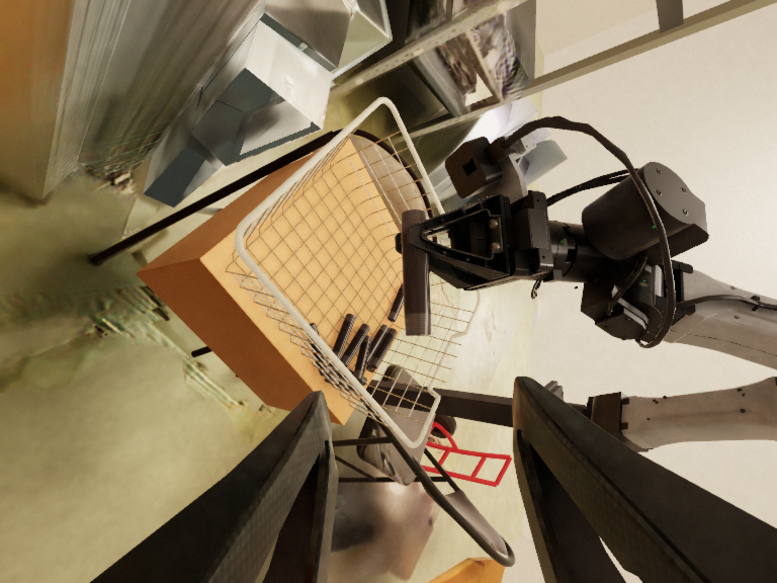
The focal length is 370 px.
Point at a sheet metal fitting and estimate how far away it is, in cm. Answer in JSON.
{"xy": [177, 169], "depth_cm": 120.4}
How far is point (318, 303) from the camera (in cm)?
70.7
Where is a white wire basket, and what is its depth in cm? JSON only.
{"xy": [237, 241], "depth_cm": 42.2}
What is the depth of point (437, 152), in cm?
176.4
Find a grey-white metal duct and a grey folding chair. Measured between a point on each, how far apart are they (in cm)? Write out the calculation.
Grey-white metal duct: at (304, 103), depth ≈ 71.8 cm
Grey folding chair: at (370, 450), depth ≈ 126.0 cm
Gap in the image plane ≈ 90.2 cm
Depth gap = 126.0 - 71.8 = 54.2 cm
Straight-line distance = √(gap in the image plane² + depth gap²) = √(90.2² + 54.2²) = 105.2 cm
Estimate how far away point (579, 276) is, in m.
0.350
